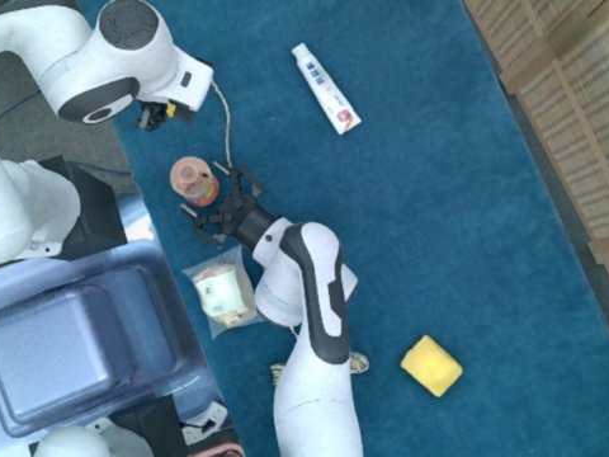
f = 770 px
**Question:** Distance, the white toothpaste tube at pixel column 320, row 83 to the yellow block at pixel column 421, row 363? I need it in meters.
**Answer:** 0.55 metres

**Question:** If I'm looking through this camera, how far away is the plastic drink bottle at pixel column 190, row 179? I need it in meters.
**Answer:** 1.25 metres

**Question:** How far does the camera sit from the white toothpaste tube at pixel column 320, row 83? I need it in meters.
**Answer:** 1.44 metres

